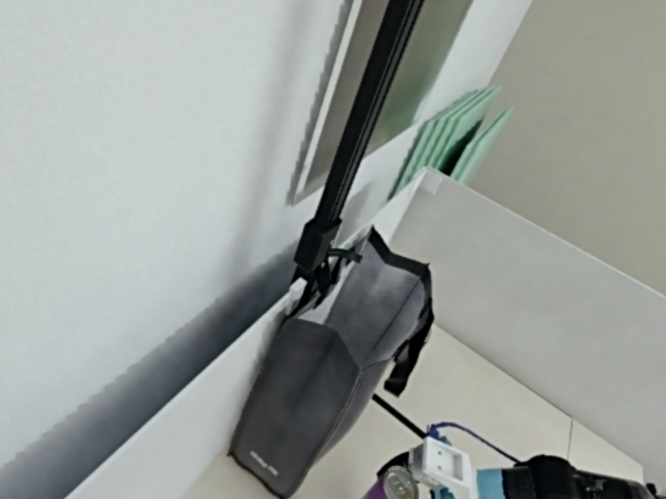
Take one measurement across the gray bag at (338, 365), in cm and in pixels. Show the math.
Real span ≈ 46.8 cm
Edges: (267, 490), (402, 255)
Span in pixels = √((402 − 267)² + (490 − 255)²) = 271 px
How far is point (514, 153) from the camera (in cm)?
204.4
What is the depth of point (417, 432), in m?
0.92
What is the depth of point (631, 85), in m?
1.71
